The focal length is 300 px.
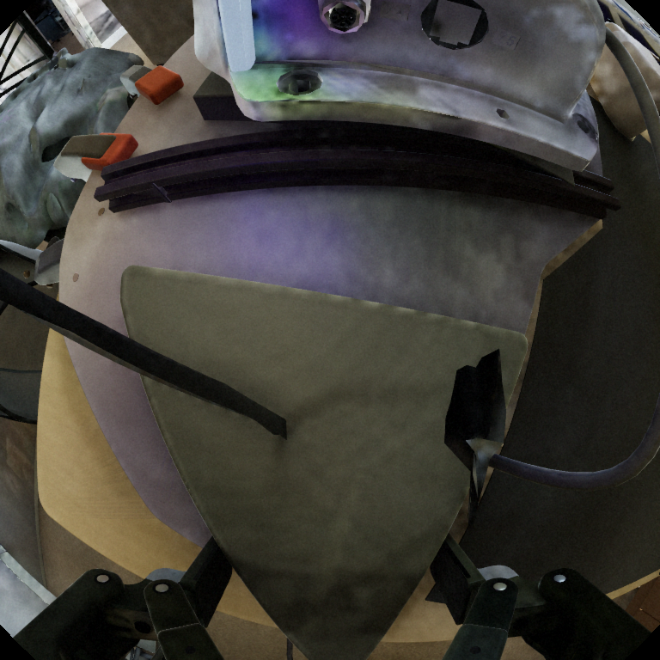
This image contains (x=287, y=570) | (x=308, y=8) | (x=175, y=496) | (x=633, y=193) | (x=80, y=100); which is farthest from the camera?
(x=80, y=100)

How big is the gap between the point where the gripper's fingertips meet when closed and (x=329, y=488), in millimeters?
46

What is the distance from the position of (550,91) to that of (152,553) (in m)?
0.30

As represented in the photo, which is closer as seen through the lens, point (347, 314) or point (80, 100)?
point (347, 314)

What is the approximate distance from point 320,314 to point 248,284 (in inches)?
1.03

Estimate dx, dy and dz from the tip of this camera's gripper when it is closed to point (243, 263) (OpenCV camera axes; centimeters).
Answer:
(-3.9, -12.1, 1.7)

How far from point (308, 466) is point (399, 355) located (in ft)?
0.15

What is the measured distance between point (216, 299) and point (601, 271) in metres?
0.22

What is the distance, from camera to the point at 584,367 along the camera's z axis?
132 millimetres

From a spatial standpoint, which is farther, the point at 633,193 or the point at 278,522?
the point at 633,193

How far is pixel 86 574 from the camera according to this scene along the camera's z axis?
4.8 centimetres

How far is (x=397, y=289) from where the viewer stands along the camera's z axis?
12.5 centimetres

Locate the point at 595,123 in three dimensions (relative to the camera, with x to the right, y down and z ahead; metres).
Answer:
(0.134, -0.104, 0.085)

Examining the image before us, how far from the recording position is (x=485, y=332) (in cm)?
9.6

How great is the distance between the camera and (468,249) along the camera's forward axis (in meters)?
0.13

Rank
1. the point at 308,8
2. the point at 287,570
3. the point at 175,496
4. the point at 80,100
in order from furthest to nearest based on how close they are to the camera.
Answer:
1. the point at 80,100
2. the point at 175,496
3. the point at 287,570
4. the point at 308,8

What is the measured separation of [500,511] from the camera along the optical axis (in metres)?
0.12

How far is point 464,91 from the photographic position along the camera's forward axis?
84mm

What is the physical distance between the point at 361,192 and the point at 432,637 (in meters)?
0.26

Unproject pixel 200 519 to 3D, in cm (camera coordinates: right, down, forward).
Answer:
(-5.9, 8.7, 11.3)

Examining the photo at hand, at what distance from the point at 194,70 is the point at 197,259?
0.525ft

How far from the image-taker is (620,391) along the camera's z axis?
13.0cm

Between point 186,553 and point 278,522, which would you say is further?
point 186,553

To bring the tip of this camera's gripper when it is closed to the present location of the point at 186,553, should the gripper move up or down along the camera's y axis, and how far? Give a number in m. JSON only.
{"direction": "down", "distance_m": 0.030}

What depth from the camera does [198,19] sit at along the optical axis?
0.07 metres

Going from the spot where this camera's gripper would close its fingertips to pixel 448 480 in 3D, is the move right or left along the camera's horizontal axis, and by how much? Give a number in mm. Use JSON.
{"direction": "right", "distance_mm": 39}

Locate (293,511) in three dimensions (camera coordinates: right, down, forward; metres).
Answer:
(-0.012, 0.060, 0.088)
